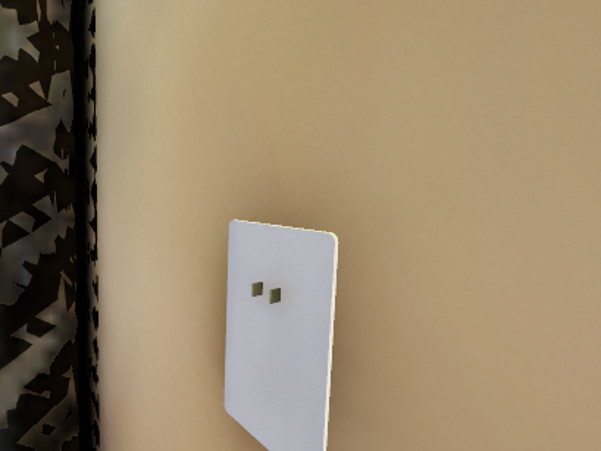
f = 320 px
1. depth of the socket at [269, 351]
Give it in mm. Tell me briefly.
About 152 millimeters from the camera.
2. In terms of depth, which comes first from the camera: the spot at pixel [279, 130] or the spot at pixel [463, 425]? Tell me briefly.
That would be the spot at pixel [463, 425].
3. how far is it the socket at [269, 351] to the spot at pixel [108, 200]
Give it in mm. Tell me briefly.
Best guess: 275 millimeters.
4. Depth of the spot at pixel [108, 200] from the viewer? Give it in mm. Tell me briefly.
The spot at pixel [108, 200] sits about 328 millimeters away.
5. Distance of the spot at pixel [300, 21] from the lens? Give it in mm. Tell me briefly.
135 millimeters or so.
6. Which is nearer to us in this shot, the spot at pixel [262, 412] or the spot at pixel [497, 71]? Tell me briefly.
The spot at pixel [497, 71] is nearer the lens.
7. I'd like to know the distance between the spot at pixel [262, 412] and the spot at pixel [497, 71]. Give it in mm. Tell me briefly.
Just about 166 millimeters.
8. What is the true 3D distance from the spot at pixel [434, 231] to the spot at pixel [279, 130]? Give it in mm. Tell me briefly.
About 81 millimeters, straight-line.
